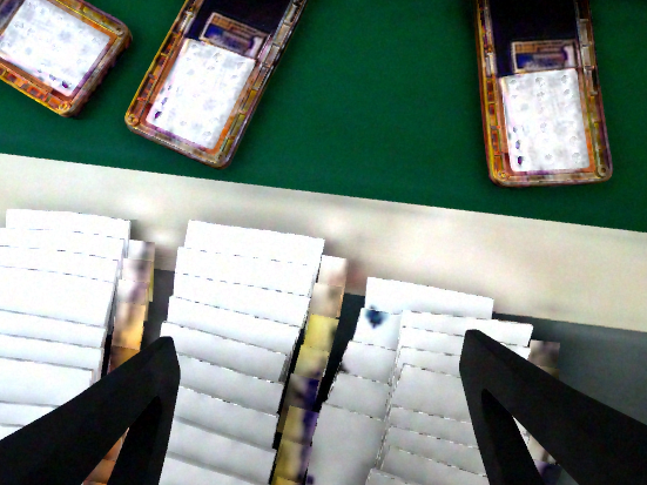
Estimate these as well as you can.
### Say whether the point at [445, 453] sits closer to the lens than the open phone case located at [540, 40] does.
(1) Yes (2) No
1

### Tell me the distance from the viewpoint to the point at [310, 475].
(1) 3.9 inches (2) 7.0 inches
2

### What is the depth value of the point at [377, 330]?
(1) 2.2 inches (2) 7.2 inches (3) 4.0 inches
2

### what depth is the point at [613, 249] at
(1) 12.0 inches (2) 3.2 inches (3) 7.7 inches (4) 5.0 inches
3

